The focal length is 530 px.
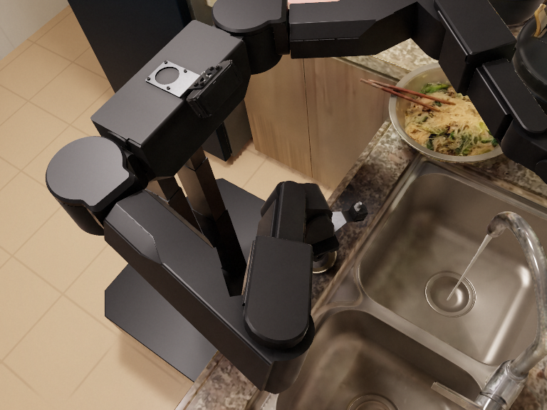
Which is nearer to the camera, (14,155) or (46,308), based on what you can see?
(46,308)

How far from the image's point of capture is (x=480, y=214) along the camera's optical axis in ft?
3.935

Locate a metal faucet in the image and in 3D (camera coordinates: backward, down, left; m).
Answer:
(481, 403), at (-0.827, 0.312, -0.327)

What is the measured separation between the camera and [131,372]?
1.782 m

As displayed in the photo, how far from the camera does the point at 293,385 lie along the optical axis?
102.8cm

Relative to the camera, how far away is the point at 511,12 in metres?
1.296

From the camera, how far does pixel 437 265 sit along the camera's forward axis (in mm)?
1253

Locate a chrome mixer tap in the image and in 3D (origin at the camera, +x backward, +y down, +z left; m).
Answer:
(512, 370), at (-0.825, 0.260, -0.375)

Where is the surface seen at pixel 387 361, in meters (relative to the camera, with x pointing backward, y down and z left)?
(-1.114, 0.331, -0.242)

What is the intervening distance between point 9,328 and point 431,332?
59.84 inches

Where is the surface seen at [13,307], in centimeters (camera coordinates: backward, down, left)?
(-195.9, 38.1, 96.9)

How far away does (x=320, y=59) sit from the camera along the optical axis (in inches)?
59.72

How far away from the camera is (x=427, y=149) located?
108.8 centimetres

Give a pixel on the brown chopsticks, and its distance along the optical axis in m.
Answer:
(391,87), 1.173 m

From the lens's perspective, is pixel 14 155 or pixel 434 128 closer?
pixel 434 128

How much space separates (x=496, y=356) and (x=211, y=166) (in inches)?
55.12

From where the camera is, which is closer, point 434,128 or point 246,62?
point 246,62

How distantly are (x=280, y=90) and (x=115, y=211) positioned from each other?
111.4 centimetres

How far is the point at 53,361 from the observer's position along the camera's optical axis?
183.1 centimetres

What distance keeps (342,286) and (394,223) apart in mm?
238
